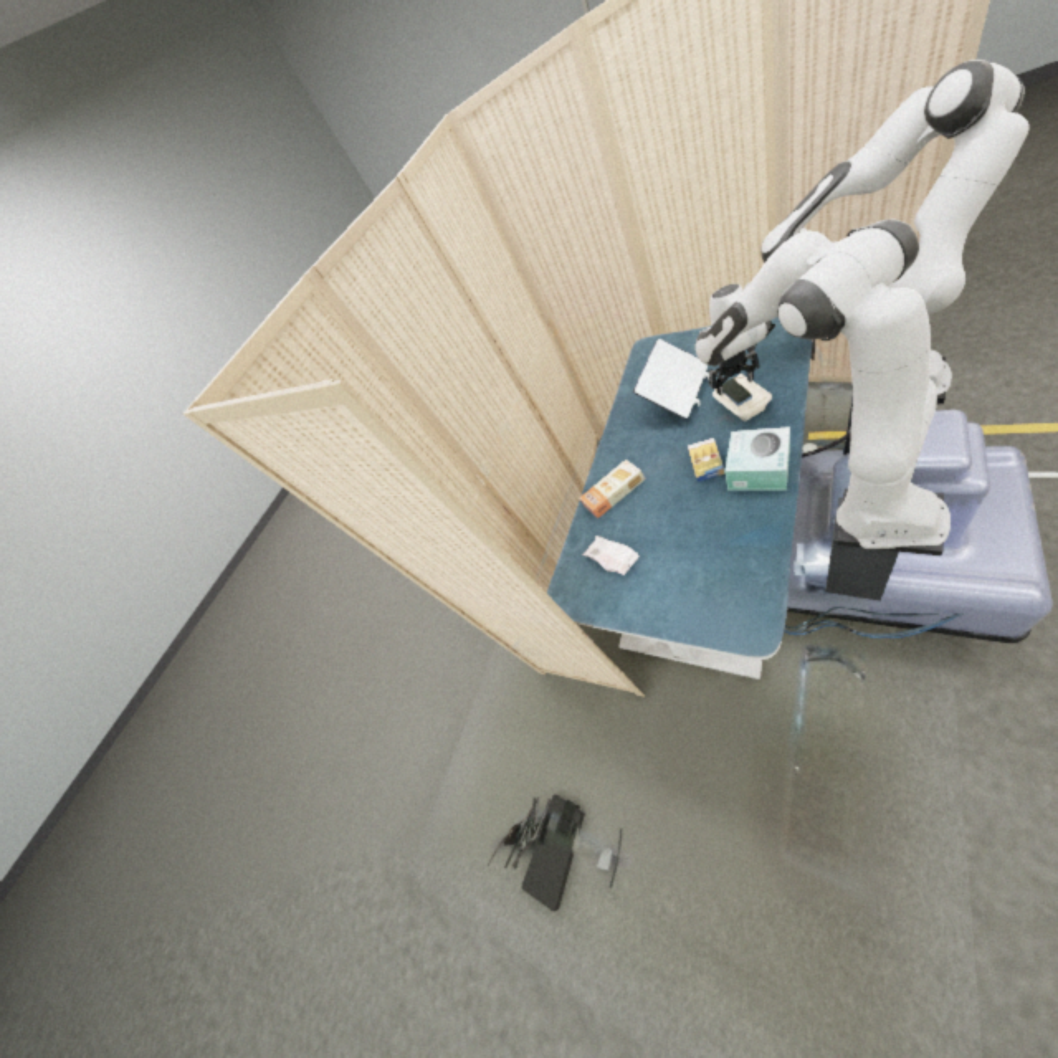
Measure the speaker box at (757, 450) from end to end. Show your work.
True size ≈ 18.4 cm
Edge pixels: (757, 429), (757, 488)
Size in pixels = 488 − 429 = 59 px
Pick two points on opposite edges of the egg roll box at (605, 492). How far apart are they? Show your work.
True size ≈ 22.7 cm
Edge pixels: (587, 508), (637, 467)
Size in pixels = √((637 − 587)² + (508 − 467)²) = 65 px
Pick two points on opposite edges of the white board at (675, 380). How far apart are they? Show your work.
True size ≈ 22.5 cm
Edge pixels: (644, 365), (698, 391)
Size in pixels = √((698 − 644)² + (391 − 365)²) = 60 px
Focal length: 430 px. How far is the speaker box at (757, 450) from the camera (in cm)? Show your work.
Depth = focal length × true size ÷ size in pixels = 430 × 18.4 ÷ 59 = 134.1 cm
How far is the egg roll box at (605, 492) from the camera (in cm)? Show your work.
Depth = focal length × true size ÷ size in pixels = 430 × 22.7 ÷ 65 = 150.2 cm
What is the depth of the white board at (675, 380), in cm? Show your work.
Depth = focal length × true size ÷ size in pixels = 430 × 22.5 ÷ 60 = 161.2 cm
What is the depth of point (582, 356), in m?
2.358
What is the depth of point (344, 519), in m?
1.138
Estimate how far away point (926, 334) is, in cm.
70.8
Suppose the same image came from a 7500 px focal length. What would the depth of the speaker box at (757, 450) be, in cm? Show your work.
Depth = focal length × true size ÷ size in pixels = 7500 × 18.4 ÷ 59 = 2339.0 cm
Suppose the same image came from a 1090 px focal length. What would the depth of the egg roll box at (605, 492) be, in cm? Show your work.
Depth = focal length × true size ÷ size in pixels = 1090 × 22.7 ÷ 65 = 380.7 cm
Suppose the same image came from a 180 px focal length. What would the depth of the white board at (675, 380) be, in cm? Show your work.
Depth = focal length × true size ÷ size in pixels = 180 × 22.5 ÷ 60 = 67.5 cm
